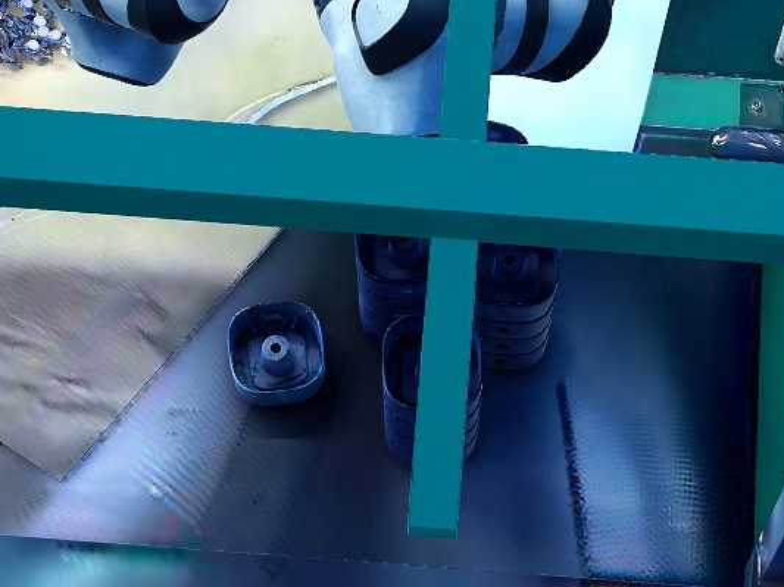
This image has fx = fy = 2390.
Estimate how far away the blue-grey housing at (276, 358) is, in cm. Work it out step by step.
True size: about 8.8 cm
Edges: (269, 303), (283, 404)
Apparent size = sqrt((283 - 269)^2 + (404 - 303)^2) = 102 px
Depth = focal length * true size / apparent size = 2390 * 8.8 / 102 = 206.2 cm
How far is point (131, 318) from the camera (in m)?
2.096
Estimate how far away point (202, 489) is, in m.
2.049
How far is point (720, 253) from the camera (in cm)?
123.5
